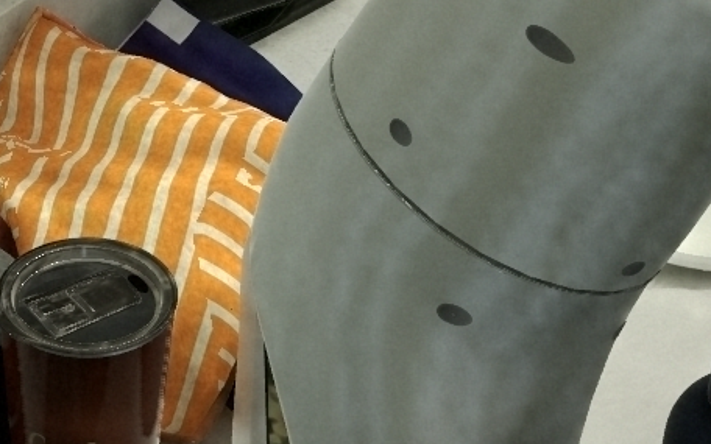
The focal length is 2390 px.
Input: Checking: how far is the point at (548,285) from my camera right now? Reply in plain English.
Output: Close to 63 cm.
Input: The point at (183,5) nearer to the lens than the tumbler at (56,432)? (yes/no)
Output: no
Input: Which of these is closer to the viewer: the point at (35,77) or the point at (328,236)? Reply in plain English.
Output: The point at (328,236) sits closer.
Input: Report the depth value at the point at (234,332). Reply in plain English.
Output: The camera is 133 cm from the point at (234,332).
